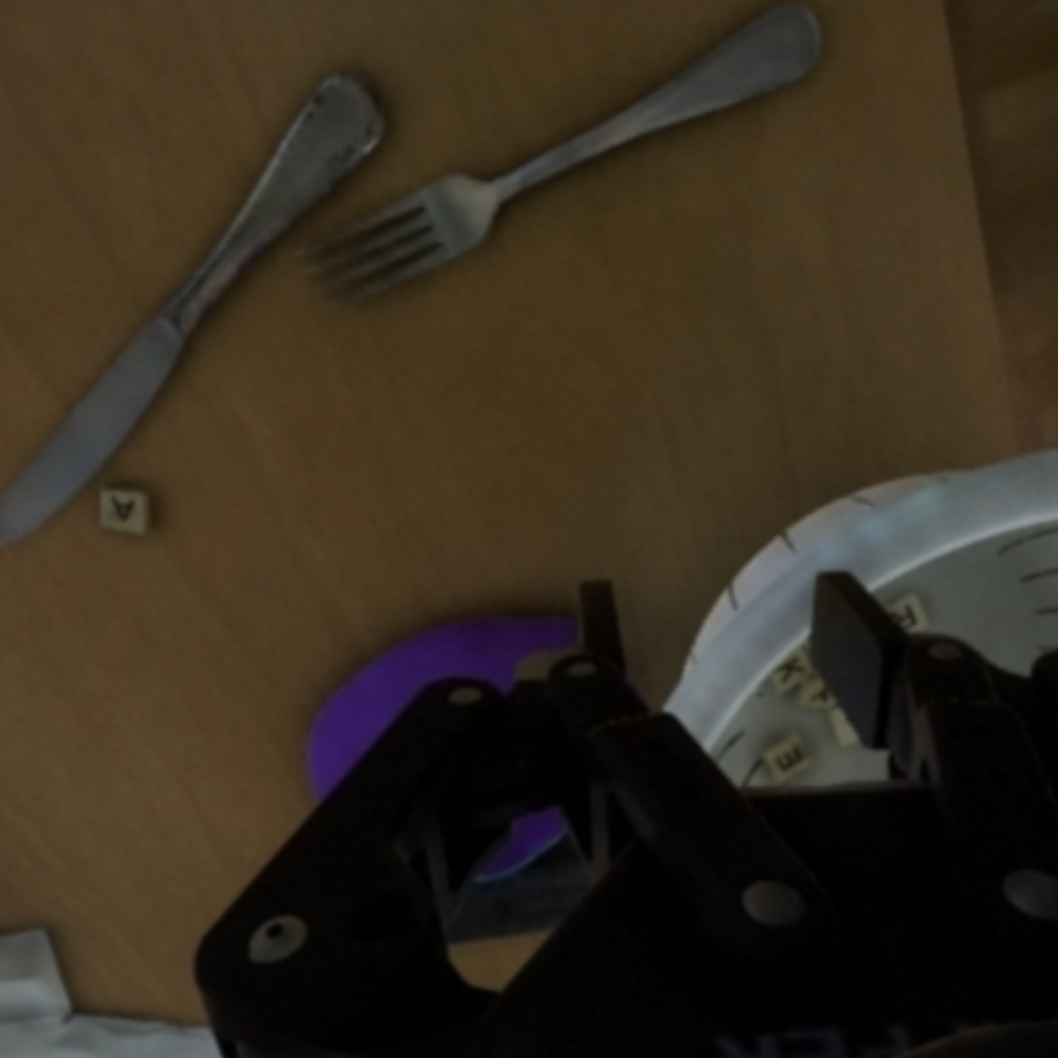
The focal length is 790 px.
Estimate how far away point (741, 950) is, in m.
0.071
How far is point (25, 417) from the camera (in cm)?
33.4
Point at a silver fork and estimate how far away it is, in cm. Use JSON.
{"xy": [779, 50], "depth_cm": 28.9}
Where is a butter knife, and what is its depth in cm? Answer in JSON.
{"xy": [72, 455], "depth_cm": 33.8}
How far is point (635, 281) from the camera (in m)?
0.322
